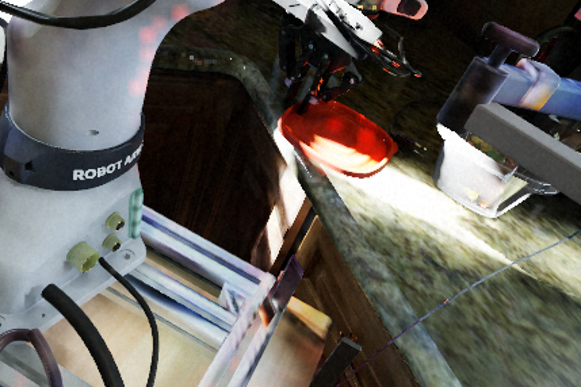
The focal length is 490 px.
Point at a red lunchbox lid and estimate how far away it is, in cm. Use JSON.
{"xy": [310, 133], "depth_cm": 67.8}
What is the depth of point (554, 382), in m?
0.477
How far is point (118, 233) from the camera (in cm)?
48.6
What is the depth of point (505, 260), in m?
0.598
